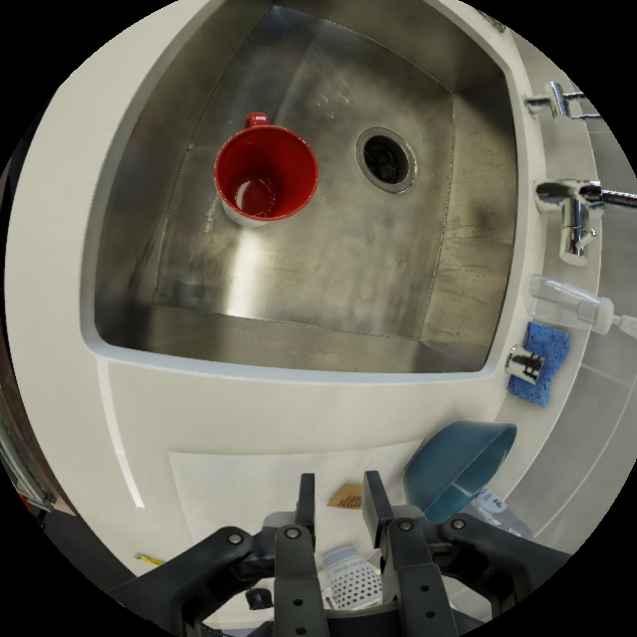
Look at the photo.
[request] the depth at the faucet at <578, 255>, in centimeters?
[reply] 15.9
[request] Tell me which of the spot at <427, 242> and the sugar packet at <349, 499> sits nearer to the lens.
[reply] sugar packet at <349, 499>
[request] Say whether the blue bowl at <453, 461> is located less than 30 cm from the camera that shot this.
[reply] Yes
